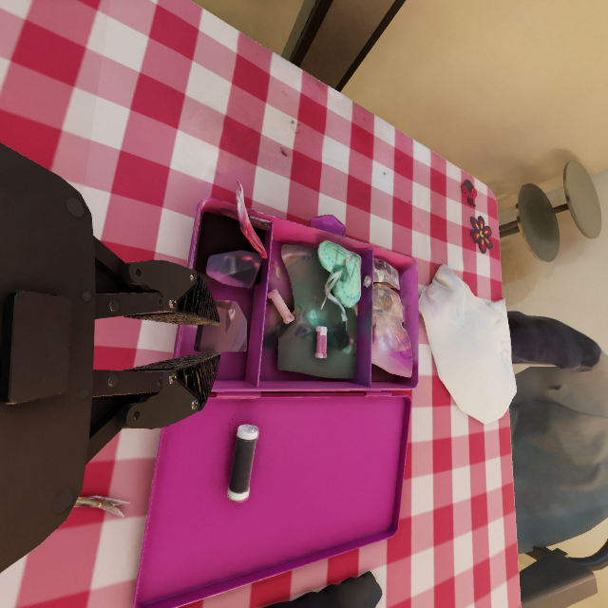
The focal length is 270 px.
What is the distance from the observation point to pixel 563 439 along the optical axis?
84.6 cm

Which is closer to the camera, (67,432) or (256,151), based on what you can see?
(67,432)

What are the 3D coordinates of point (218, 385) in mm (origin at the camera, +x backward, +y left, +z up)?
(-243, 76, -72)

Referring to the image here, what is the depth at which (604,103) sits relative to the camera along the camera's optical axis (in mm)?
1108

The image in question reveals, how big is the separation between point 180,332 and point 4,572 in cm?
20.2

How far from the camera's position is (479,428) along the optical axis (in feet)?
1.511

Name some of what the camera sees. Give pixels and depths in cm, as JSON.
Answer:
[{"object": "white cloth", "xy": [464, 326], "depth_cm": 43.6}, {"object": "black cylinder", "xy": [237, 491], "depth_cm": 23.9}, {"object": "navy garment", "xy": [537, 346], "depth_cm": 71.8}, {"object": "flat brownish-mauve slab", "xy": [230, 322], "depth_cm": 21.4}]

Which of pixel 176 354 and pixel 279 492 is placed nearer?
pixel 176 354

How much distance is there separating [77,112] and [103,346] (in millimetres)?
214

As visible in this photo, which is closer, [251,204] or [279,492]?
[279,492]

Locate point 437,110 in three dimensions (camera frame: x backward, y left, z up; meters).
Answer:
(-1.215, -0.595, 0.862)

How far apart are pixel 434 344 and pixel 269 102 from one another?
412 mm

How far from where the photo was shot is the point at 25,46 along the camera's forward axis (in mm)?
237

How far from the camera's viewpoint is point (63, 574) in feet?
0.675

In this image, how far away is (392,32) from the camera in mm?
952

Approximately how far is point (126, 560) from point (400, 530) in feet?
1.031

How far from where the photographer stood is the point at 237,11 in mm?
940

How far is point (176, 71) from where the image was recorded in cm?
29.7
